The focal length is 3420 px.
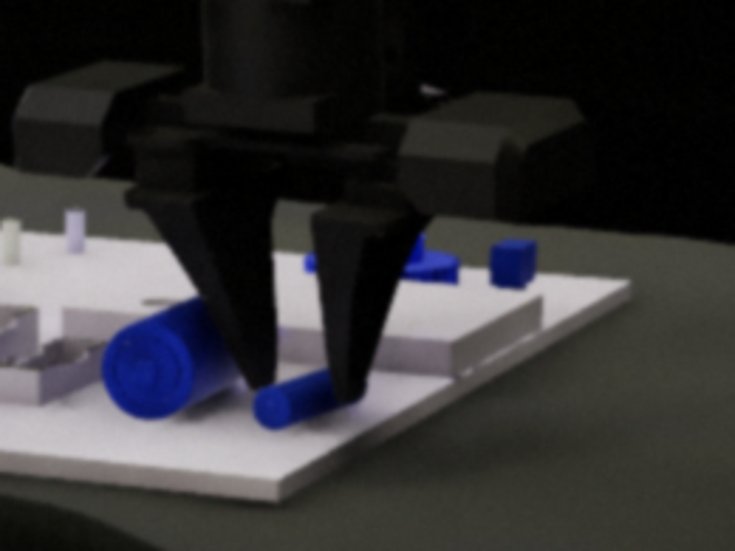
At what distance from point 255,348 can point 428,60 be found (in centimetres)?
11.0

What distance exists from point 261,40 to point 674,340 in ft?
0.991

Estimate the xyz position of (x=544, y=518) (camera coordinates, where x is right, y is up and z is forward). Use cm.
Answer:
(5.3, -7.3, 102.0)

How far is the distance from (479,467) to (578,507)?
5.8cm

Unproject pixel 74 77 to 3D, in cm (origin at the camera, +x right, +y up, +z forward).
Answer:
(-9.6, 6.5, 112.6)

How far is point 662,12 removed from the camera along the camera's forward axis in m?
2.028

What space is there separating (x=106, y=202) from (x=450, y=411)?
47.8 centimetres

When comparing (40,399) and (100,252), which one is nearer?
(40,399)

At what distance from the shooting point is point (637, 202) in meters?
2.046

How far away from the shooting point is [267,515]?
1.025 m

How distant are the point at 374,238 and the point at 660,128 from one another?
3.151ft

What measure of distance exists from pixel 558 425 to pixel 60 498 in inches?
8.03

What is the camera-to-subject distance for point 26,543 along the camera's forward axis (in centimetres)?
99.2

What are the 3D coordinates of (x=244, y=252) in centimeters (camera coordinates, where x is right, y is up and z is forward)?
(-4.0, 0.7, 111.1)

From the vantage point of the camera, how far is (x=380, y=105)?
3.556 feet

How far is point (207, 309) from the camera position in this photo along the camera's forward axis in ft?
3.638

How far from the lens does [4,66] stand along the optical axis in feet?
7.074

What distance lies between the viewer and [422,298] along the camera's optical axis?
126.4 centimetres

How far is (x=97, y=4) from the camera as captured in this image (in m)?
2.133

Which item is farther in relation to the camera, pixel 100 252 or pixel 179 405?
pixel 100 252
